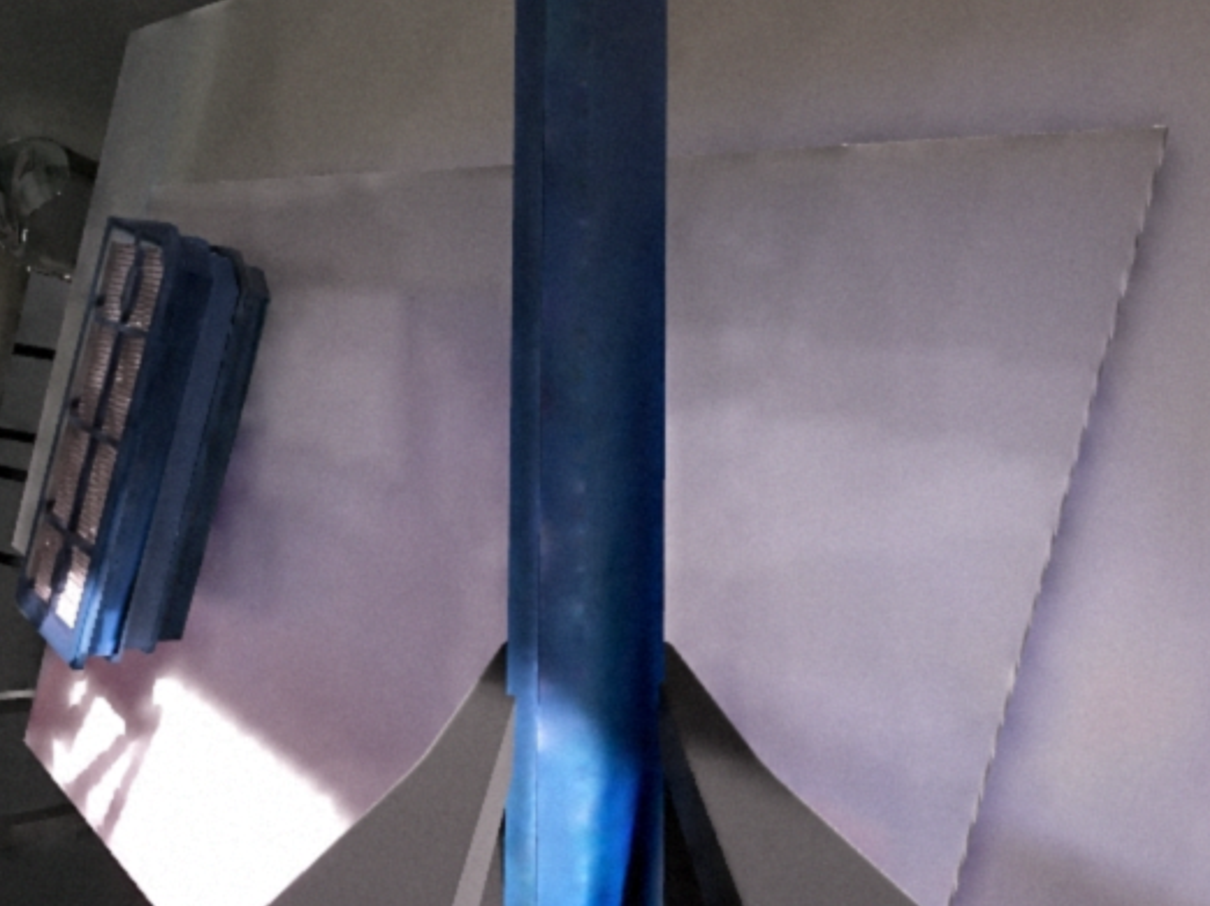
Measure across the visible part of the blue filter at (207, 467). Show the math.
Real span ≈ 19.6 cm
Edges: (179, 639), (242, 257)
Span in pixels = √((242 - 179)² + (639 - 257)²) = 387 px
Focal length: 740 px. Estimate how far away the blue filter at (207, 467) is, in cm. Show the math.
Depth = focal length × real span / span in pixels = 740 × 19.6 / 387 = 37.5 cm
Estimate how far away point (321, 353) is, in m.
0.339
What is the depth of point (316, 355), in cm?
34.1
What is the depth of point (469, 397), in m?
0.280
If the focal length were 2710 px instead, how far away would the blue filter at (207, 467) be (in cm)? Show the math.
Depth = focal length × real span / span in pixels = 2710 × 19.6 / 387 = 137.3 cm
